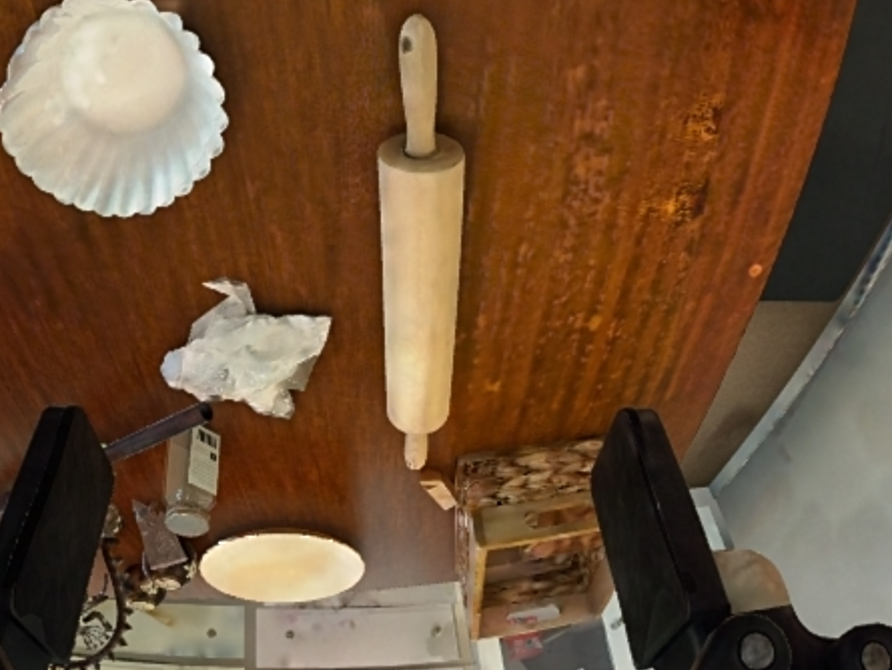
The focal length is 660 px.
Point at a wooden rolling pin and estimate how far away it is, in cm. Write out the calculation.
Location: (431, 261)
Edges: (383, 241), (460, 241)
Apparent span = 460 − 383 = 77 px
True span ≈ 5.4 cm
Distance = focal length × true span / apparent span = 660 × 5.4 / 77 = 46.3 cm
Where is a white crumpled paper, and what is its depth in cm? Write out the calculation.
Location: (233, 370)
Edges: (191, 329), (308, 376)
Apparent span = √((308 − 191)² + (376 − 329)²) = 126 px
True span ≈ 11.1 cm
Distance = focal length × true span / apparent span = 660 × 11.1 / 126 = 58.1 cm
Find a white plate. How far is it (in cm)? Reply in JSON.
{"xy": [325, 572], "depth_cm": 87.9}
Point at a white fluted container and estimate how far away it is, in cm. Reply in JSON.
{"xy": [151, 97], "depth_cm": 41.6}
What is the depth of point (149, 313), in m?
0.547
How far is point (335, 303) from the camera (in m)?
0.553
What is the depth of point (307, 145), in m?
0.451
